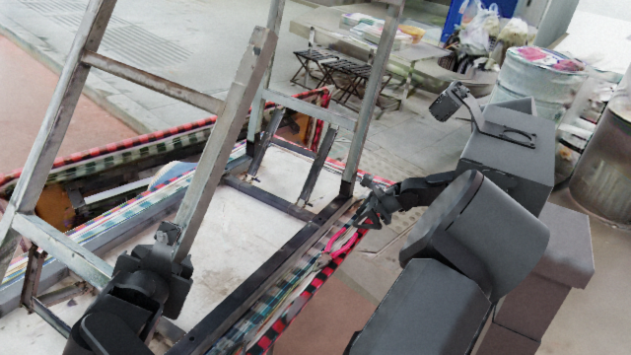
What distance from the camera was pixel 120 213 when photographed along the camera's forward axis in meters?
1.124

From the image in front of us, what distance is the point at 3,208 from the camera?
49.50 inches

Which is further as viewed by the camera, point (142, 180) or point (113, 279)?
point (142, 180)

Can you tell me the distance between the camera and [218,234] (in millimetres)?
1105

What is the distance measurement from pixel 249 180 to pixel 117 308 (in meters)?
0.858

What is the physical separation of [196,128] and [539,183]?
120.2 cm

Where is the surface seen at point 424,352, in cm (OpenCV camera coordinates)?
(9.7, 15.6, 38.7)

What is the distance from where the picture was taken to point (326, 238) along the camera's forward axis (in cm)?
114.3

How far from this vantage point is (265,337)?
0.855 meters

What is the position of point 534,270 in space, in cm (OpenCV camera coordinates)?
(31.3, 13.3, 61.9)

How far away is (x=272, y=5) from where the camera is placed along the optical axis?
123.7cm

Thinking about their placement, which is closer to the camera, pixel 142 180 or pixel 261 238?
pixel 261 238

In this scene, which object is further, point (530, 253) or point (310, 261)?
point (310, 261)

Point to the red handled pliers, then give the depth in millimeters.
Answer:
(323, 263), 1040 millimeters

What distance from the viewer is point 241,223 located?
1.154 metres

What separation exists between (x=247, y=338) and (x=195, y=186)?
357 millimetres

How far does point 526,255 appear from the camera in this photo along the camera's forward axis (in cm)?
44.3

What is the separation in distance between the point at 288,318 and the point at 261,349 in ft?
0.305
